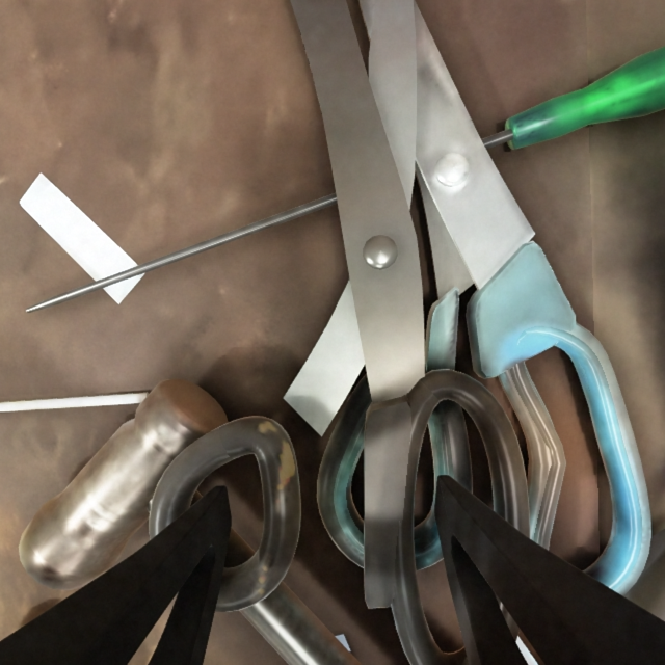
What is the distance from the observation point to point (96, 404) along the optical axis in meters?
0.144

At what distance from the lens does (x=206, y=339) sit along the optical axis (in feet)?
0.463

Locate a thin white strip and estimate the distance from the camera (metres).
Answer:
(49, 403), 0.147 metres

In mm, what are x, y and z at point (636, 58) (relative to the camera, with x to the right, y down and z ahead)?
(88, -79, 109)

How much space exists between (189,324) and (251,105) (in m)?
0.084

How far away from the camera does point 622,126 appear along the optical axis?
0.405ft

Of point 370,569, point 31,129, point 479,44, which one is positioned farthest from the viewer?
point 31,129

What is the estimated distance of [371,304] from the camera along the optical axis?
4.41 inches

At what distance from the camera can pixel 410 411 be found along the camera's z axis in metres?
0.108

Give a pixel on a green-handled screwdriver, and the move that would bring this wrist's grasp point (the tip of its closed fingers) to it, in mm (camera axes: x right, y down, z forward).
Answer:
[607,98], offset (80, -115, 3)

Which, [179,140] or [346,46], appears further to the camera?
[179,140]

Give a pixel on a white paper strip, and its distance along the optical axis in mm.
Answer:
(102, 260), 148 mm

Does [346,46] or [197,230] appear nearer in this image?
[346,46]

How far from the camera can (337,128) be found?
0.375 ft

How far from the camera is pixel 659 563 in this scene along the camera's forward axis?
0.370 feet

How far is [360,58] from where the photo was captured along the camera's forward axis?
114 mm

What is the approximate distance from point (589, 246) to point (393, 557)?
0.114 meters

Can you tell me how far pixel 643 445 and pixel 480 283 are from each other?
7.5 centimetres

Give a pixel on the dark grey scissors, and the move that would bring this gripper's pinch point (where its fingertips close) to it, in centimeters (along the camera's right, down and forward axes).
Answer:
(378, 202), offset (1.4, -8.6, 0.6)

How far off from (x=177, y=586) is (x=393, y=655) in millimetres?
96

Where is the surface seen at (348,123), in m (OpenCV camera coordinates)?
(0.005, -0.063, 0.114)
